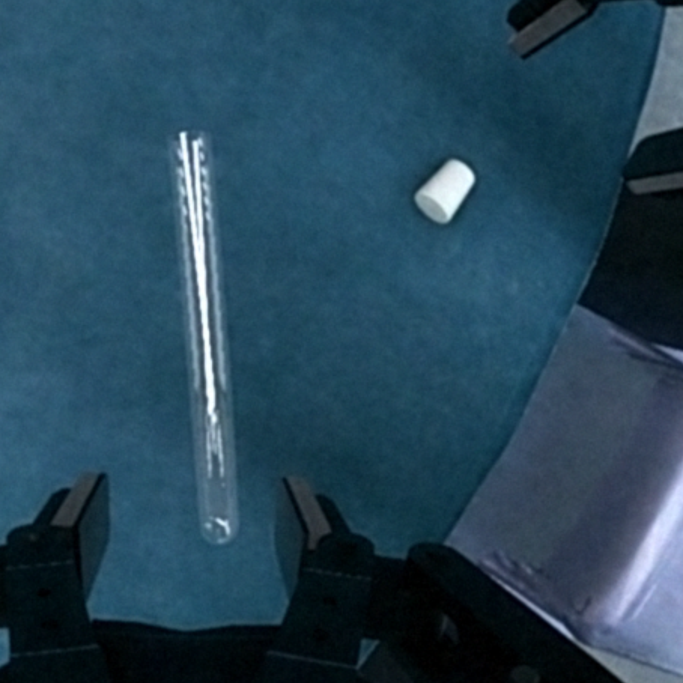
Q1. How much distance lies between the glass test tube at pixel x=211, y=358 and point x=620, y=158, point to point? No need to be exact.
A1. 27 cm

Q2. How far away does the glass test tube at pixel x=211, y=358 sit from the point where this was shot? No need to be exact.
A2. 24 cm

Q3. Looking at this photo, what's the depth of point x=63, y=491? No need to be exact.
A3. 13 cm

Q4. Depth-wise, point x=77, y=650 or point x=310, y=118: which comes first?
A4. point x=77, y=650

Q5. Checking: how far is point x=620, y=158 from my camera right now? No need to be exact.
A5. 30 cm

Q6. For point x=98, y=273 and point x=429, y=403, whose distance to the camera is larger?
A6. point x=429, y=403

